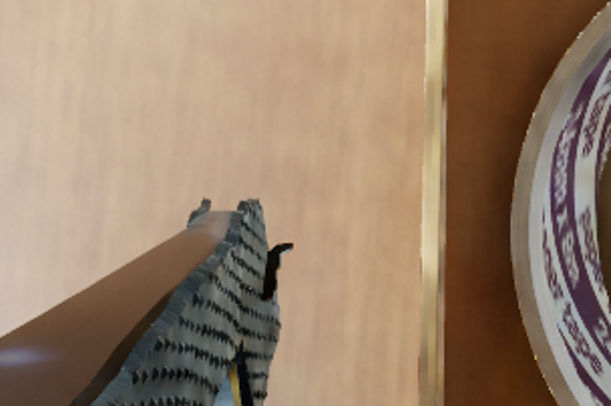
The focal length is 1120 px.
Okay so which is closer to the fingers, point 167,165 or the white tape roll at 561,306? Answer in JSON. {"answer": "white tape roll"}
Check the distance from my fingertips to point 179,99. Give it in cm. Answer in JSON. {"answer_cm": 11.6}
